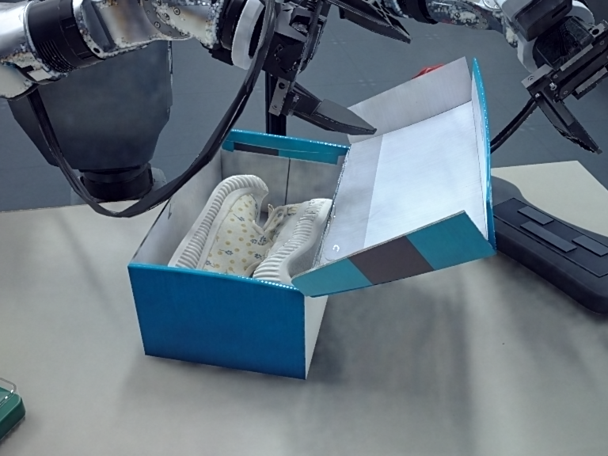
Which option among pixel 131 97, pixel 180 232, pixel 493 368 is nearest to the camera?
pixel 493 368

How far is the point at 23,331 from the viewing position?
580 mm

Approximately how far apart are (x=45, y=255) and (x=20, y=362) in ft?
0.467

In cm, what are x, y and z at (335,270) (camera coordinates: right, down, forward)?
(2.1, 2.9, 45.2)

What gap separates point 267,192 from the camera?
646 millimetres

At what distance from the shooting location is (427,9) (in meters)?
0.674

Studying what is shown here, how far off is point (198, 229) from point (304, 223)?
9.1 centimetres

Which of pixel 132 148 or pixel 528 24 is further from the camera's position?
pixel 132 148

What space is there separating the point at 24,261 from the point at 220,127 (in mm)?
286

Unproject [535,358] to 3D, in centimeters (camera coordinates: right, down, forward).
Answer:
(19.8, 11.1, 56.5)

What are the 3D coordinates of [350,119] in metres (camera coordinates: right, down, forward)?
(0.039, -0.092, 0.560)

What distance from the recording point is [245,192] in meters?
0.628

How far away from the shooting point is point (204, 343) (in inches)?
21.16

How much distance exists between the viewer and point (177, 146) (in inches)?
95.14

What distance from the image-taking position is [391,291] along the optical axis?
0.631 m

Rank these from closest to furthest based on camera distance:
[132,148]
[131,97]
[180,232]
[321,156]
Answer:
[180,232] → [321,156] → [131,97] → [132,148]

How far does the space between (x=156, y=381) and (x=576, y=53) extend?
1.402 ft

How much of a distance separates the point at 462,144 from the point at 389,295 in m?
0.160

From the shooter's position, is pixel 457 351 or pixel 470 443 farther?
pixel 457 351

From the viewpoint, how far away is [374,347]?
0.572 metres

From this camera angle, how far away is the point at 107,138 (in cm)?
82.0

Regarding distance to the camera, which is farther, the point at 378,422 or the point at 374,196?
the point at 374,196

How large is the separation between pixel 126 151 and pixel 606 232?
57.4cm
